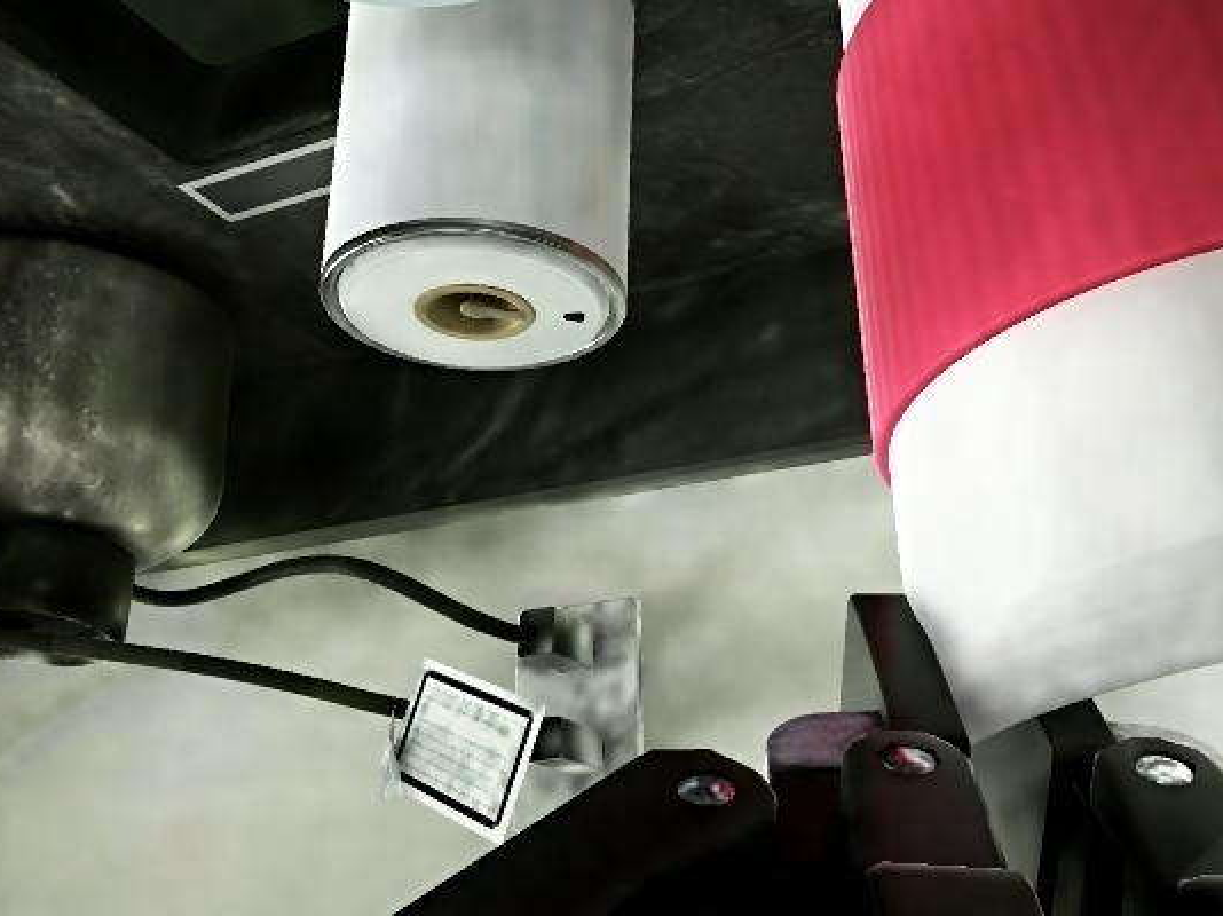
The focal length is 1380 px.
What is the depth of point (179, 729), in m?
0.740
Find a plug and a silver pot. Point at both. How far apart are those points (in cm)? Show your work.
Plug: at (559, 642), depth ≈ 60.7 cm
Silver pot: at (60, 404), depth ≈ 59.6 cm
Difference in the image plane ≈ 23.9 cm
Depth difference = 60.7 − 59.6 = 1.1 cm
Distance = √(difference in the image plane² + depth difference²) = √(23.9² + 1.1²) = 23.9 cm
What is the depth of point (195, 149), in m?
0.588
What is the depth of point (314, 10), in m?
0.830
